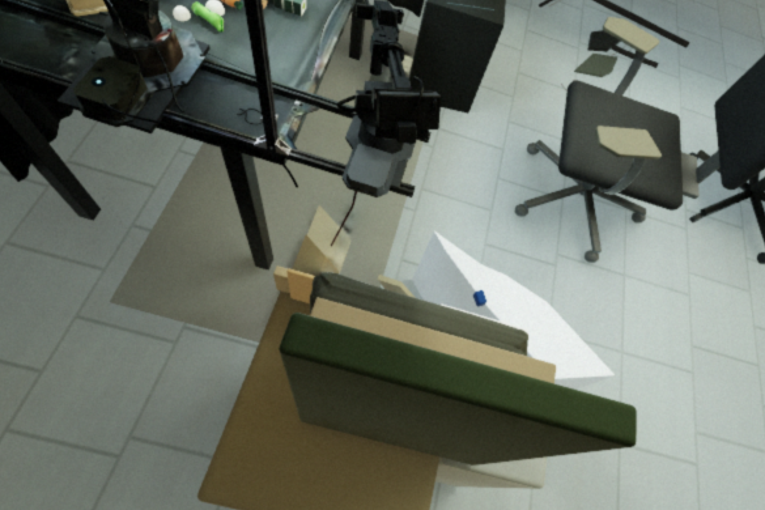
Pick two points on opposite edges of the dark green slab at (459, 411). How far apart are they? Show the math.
True span ≈ 34.0 cm
Opposite edges: (282, 362), (602, 451)
Span in pixels = √((602 - 282)² + (451 - 362)²) = 332 px
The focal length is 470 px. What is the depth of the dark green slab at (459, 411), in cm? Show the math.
Depth = focal length · true span / span in pixels = 470 · 34.0 / 332 = 48.1 cm
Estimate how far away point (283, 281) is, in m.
0.938
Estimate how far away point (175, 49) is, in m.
1.020
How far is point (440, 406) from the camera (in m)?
0.476
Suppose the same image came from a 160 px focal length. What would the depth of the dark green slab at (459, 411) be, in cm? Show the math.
Depth = focal length · true span / span in pixels = 160 · 34.0 / 332 = 16.4 cm
